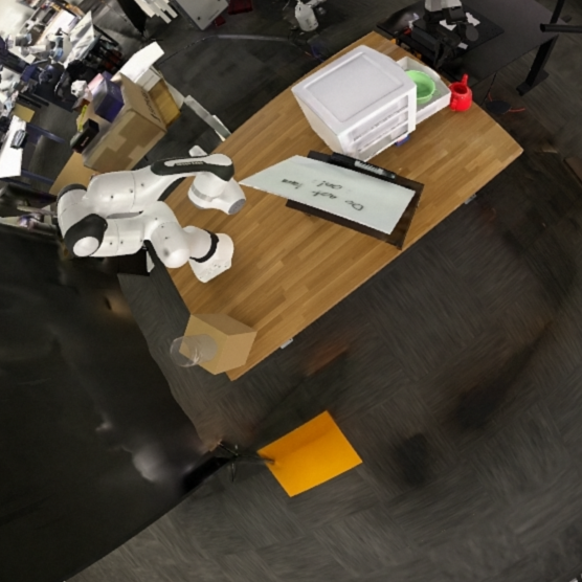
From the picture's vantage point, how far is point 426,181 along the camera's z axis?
999mm

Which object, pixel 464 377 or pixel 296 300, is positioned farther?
pixel 464 377

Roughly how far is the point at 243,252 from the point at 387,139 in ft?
2.34

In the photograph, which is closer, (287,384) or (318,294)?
(318,294)

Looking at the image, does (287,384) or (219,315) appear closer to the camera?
(219,315)

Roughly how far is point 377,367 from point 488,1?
2.23m

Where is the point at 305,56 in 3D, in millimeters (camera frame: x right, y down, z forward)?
(92, -1902, 1989)

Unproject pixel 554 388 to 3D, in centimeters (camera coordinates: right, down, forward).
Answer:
(158.5, 59.6, 131.3)

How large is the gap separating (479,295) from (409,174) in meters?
0.94

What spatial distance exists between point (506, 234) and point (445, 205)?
87.5cm

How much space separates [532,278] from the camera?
4.638 ft

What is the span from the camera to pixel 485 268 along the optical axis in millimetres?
1523

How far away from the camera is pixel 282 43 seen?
2.07 m

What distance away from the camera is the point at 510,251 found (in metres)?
1.47

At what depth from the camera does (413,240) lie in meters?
1.01

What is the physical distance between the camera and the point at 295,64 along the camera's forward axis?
6.597ft

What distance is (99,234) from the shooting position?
0.64m
